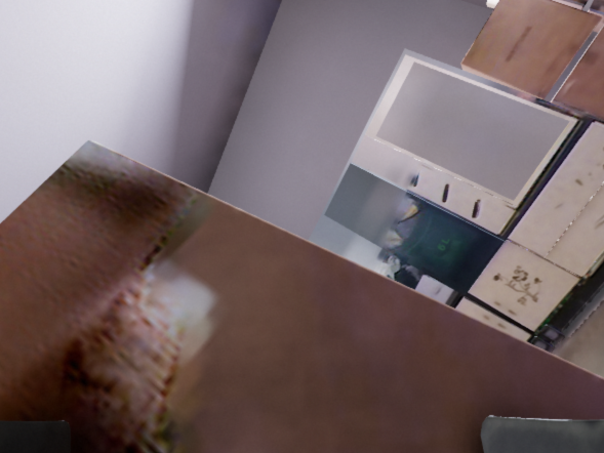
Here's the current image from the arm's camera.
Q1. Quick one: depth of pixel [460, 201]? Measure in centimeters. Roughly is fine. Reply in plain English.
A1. Pixel [460, 201] appears at a camera distance of 177 cm.

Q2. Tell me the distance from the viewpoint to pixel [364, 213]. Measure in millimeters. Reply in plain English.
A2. The z-distance from the camera to pixel [364, 213] is 1936 mm.

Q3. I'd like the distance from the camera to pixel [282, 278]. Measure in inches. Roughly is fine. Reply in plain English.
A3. Looking through the camera, pixel [282, 278] is about 5 in away.

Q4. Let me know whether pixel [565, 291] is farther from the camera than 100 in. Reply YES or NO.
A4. NO

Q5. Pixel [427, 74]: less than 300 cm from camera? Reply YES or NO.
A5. YES

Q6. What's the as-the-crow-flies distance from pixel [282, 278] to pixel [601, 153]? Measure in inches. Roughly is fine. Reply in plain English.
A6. The vector from pixel [282, 278] to pixel [601, 153] has a length of 72 in.

